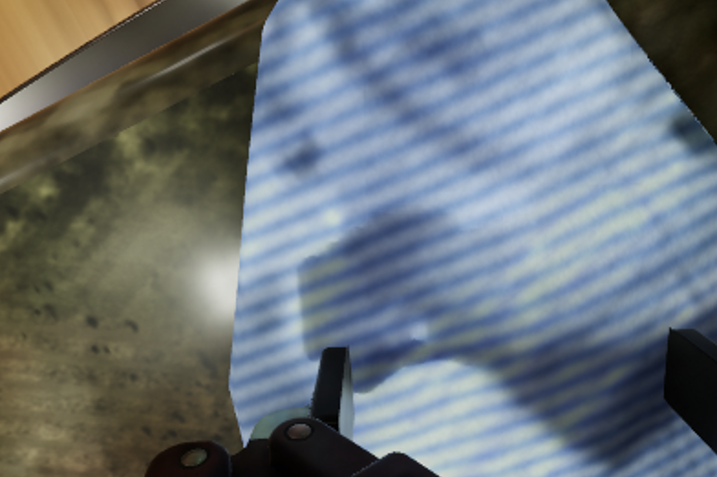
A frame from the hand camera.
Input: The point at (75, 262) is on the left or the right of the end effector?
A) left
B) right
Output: A) left
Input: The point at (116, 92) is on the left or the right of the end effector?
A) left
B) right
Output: A) left
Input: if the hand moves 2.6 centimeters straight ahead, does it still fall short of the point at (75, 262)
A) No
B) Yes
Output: A) No
